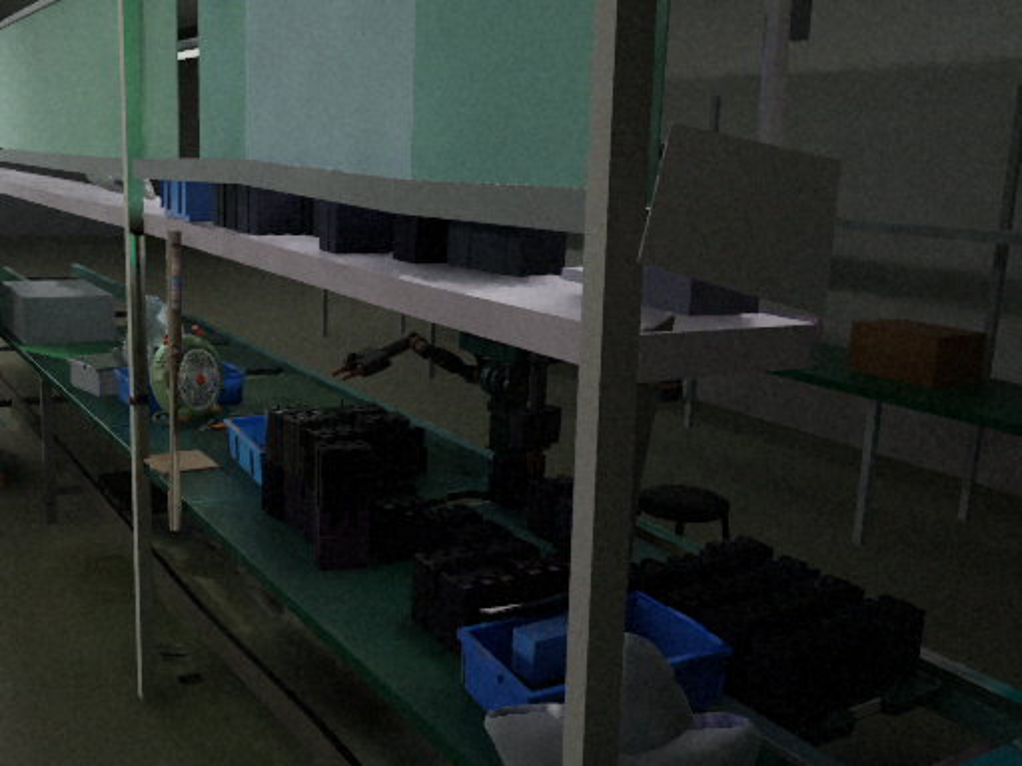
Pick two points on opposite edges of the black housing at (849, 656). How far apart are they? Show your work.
Physical size ≈ 14.8 cm
Edge pixels: (834, 612), (865, 700)
Size in pixels = sqrt((865 - 834)^2 + (700 - 612)^2) = 93 px
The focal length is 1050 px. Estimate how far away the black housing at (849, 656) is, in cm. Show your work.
Distance = focal length * physical size / size in pixels = 1050 * 14.8 / 93 = 167.1 cm
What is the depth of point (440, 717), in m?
1.635
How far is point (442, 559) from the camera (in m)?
1.936
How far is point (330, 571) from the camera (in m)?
2.188
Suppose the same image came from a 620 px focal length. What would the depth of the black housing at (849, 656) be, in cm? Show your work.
Distance = focal length * physical size / size in pixels = 620 * 14.8 / 93 = 98.7 cm
